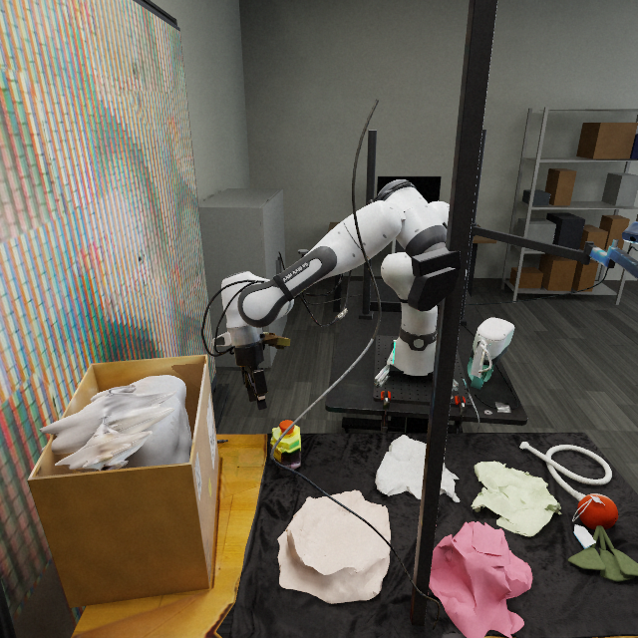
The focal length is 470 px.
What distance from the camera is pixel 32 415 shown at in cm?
110.3

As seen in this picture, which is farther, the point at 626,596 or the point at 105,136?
the point at 105,136

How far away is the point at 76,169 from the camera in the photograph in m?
1.315

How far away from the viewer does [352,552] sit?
0.919 meters

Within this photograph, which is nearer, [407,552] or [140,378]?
[407,552]

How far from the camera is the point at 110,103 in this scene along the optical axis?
1536 millimetres

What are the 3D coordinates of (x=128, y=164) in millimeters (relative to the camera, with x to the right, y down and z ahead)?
(-688, -555, 1679)

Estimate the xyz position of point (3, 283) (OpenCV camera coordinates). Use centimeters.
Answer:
(-68.1, -7.6, 100.5)

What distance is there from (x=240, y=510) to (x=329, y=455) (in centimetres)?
28.6

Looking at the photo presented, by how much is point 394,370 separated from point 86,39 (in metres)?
1.374

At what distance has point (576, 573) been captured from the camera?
92.7cm

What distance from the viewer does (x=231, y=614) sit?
85.4 cm

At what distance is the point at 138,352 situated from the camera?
5.768 feet

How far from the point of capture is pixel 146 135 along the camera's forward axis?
6.104 ft

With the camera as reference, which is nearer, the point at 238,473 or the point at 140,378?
the point at 140,378

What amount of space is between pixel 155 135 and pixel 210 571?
1.714 m

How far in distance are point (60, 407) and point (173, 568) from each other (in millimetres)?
591
